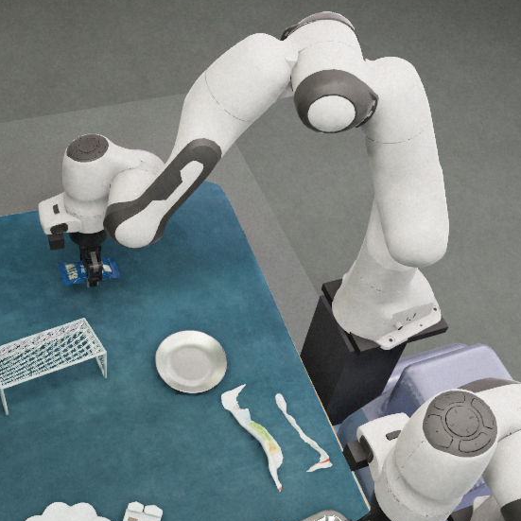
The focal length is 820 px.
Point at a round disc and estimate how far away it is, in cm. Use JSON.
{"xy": [184, 367], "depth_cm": 155.3}
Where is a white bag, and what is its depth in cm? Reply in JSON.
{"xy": [264, 440], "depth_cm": 144.4}
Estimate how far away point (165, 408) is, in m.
1.49
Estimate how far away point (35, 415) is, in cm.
145.7
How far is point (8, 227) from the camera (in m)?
1.74
